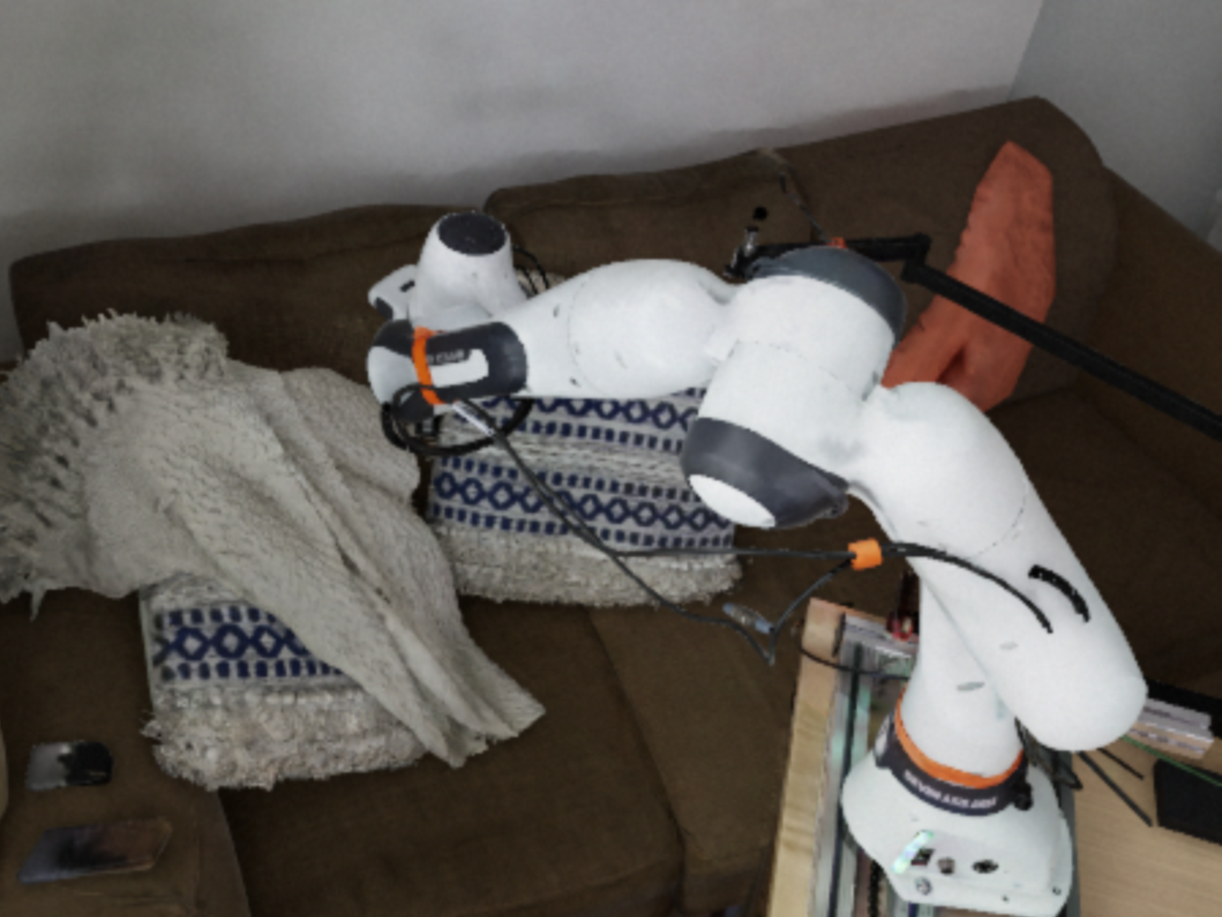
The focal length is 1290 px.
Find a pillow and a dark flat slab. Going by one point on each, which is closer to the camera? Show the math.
Pillow: pixel (301, 708), depth: about 146.0 cm
Dark flat slab: pixel (50, 863), depth: about 121.6 cm
Depths: 121.6 < 146.0
Closer to the camera: dark flat slab
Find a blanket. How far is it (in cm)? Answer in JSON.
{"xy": [276, 459], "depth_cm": 148.8}
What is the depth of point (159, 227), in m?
1.94
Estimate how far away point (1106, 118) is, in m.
2.69
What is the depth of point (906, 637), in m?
1.49
